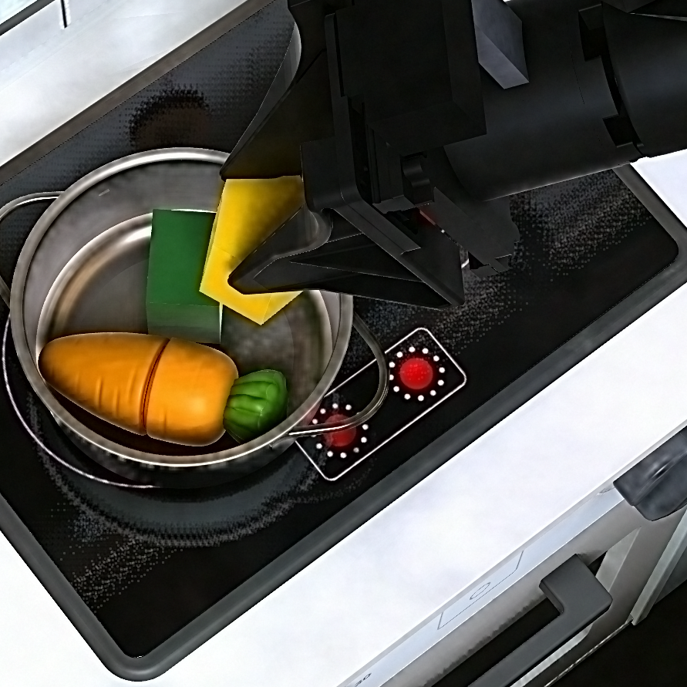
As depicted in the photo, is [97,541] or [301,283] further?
[97,541]

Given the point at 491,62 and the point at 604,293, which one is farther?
the point at 604,293

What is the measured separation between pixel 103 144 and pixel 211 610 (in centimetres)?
19.0

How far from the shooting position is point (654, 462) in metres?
1.041

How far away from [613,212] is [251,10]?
164 millimetres

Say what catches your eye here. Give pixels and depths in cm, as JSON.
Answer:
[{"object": "orange toy food", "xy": [92, 359], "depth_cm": 95.8}]

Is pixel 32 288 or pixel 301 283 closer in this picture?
pixel 301 283

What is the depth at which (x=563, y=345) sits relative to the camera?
100.3 centimetres

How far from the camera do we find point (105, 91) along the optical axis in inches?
40.79

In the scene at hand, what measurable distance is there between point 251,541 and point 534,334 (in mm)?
134

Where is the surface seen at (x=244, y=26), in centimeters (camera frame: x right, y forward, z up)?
(-3.9, 104.4, 12.5)

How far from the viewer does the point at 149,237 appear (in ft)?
3.311

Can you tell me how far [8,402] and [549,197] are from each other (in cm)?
22.2

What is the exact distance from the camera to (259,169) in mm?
885

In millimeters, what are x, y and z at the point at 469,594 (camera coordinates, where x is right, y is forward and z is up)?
(50, 1053, -99)

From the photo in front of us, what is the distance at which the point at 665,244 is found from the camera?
1018 millimetres

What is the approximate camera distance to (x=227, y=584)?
0.965 metres

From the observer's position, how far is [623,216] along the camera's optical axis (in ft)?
3.353
